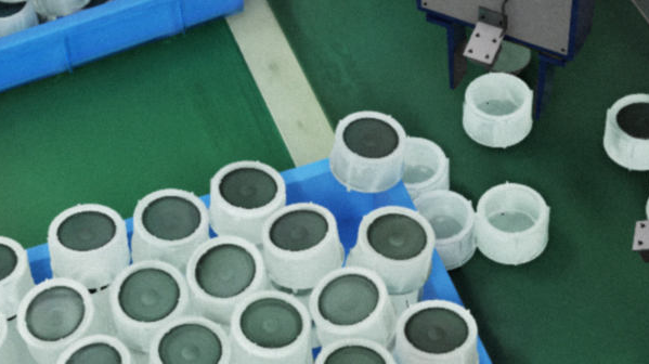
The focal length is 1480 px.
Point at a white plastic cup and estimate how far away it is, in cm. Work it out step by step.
Pixel: (506, 104)
Opposite edges: (495, 147), (500, 72)
Apparent span = √((500 - 495)² + (147 - 72)²) = 75 px
Real span ≈ 7.3 cm
Depth = focal length · real span / apparent span = 1480 · 7.3 / 75 = 144.1 cm
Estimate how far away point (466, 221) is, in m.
1.351
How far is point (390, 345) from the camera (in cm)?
117.9
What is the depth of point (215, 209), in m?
1.240
